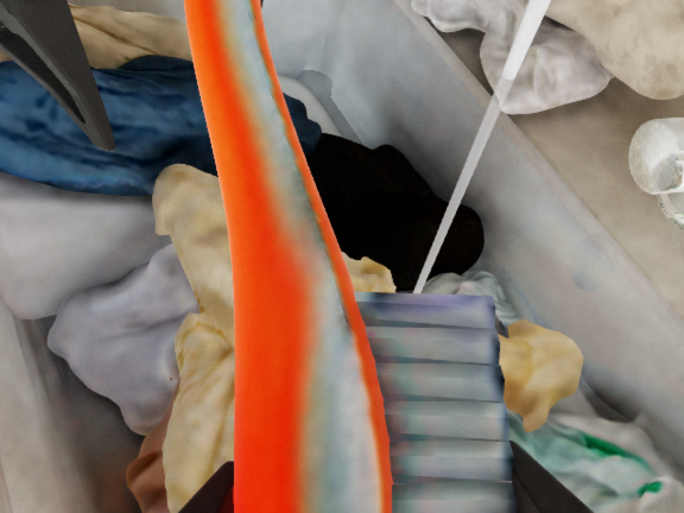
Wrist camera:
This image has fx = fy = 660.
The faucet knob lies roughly 28.4 cm from the fingertips.
